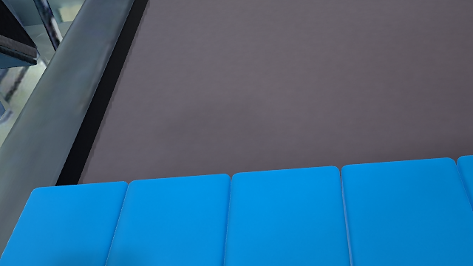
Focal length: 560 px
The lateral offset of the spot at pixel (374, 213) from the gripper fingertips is 11 cm right.
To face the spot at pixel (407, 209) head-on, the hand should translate 12 cm right and 1 cm down.
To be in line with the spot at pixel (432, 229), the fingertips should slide 12 cm right.
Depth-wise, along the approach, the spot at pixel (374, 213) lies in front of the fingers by 2 cm.
